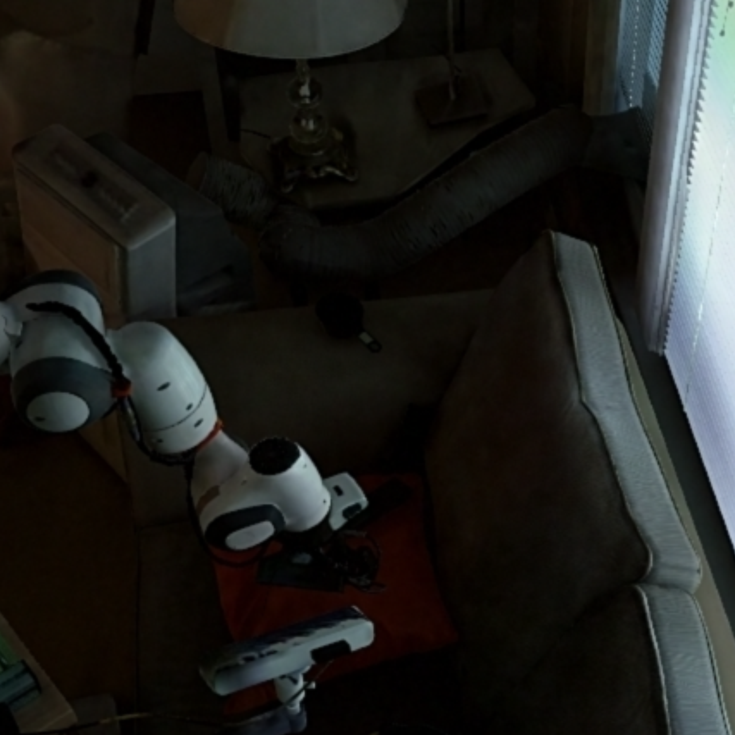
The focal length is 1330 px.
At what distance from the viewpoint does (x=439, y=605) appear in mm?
2142

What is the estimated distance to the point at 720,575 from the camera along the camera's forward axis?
221.6 centimetres

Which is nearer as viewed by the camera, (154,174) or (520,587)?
(520,587)

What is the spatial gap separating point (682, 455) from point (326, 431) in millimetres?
651

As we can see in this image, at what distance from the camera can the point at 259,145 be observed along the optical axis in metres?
3.063

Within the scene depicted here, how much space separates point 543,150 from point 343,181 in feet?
1.470

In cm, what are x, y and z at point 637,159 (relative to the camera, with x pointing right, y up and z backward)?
(58.5, 45.1, -287.5)

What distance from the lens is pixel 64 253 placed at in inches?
103.96

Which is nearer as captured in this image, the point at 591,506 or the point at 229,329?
the point at 591,506

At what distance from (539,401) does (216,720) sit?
733 millimetres

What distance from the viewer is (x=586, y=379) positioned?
6.684ft

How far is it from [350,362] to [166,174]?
58.2 cm

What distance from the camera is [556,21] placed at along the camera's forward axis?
330.4cm

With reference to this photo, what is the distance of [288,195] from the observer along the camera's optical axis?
2931mm

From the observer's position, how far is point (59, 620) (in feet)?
9.264

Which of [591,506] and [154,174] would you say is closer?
[591,506]

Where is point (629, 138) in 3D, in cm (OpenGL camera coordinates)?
(57.2, 50.1, -290.5)
